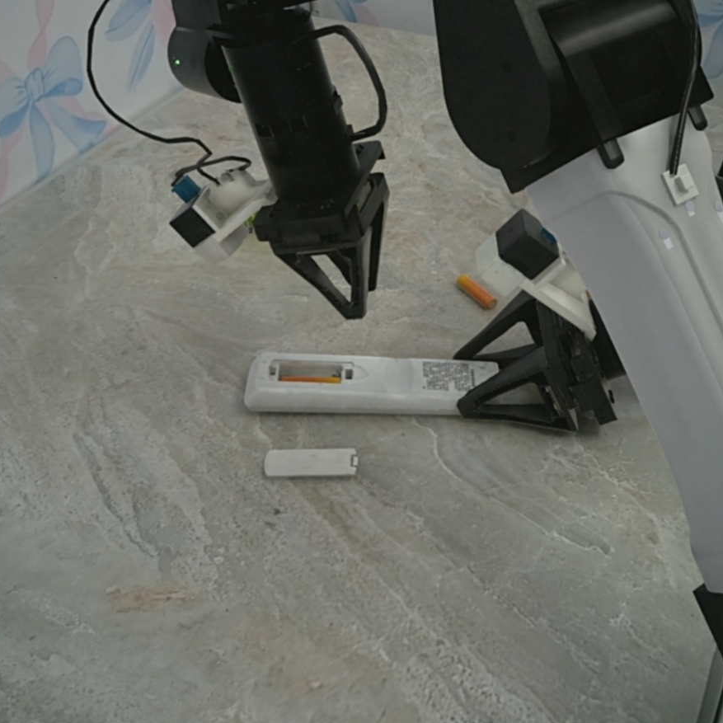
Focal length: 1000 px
Tell me which of pixel x=476, y=0 and the white remote control located at x=438, y=386 is more distant from the lens.
=> the white remote control located at x=438, y=386
Tell me which of pixel x=475, y=690 and pixel x=687, y=93 is more distant from the lens.
=> pixel x=475, y=690
Tell me which of pixel x=678, y=326 and pixel x=465, y=645 is more distant from the lens.
=> pixel x=465, y=645
Tell me which of pixel x=622, y=82 and pixel x=328, y=213 is more distant from the lens.
=> pixel x=328, y=213
